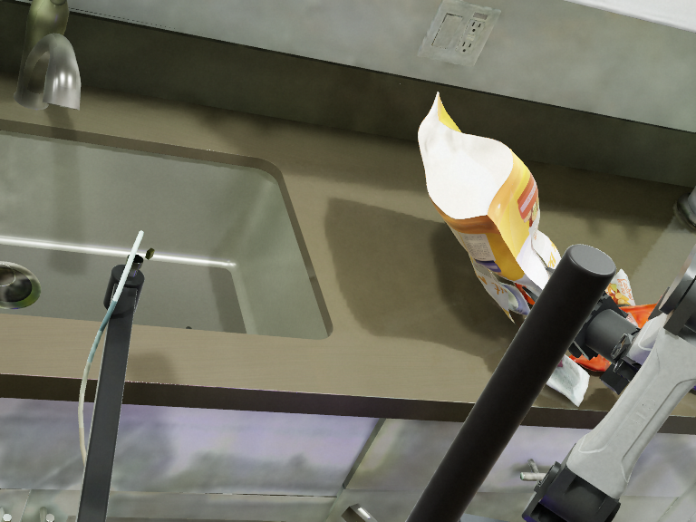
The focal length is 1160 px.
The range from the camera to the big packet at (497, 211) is 1.43 m.
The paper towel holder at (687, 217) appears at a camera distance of 2.12 m.
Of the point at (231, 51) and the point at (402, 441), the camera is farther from the point at (231, 51).
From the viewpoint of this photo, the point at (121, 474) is 1.45 m away.
